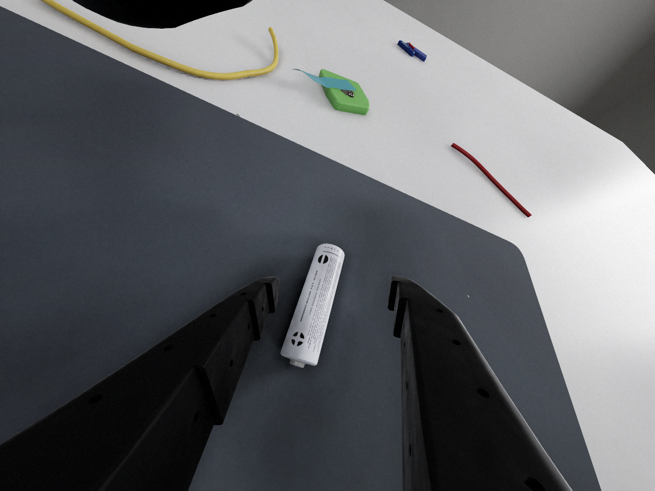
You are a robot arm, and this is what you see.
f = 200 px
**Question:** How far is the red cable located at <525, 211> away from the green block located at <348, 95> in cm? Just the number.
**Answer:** 20.3

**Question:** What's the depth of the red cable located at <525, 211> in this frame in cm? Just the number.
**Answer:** 19.9

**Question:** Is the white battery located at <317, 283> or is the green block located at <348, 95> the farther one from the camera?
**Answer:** green block

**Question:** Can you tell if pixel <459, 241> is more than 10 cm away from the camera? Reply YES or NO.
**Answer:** YES.

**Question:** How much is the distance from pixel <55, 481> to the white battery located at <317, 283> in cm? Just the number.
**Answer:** 6.8

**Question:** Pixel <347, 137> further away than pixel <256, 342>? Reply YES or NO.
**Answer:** YES.

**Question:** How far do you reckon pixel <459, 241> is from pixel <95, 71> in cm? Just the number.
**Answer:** 24.9

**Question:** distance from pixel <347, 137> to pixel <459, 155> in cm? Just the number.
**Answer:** 13.5

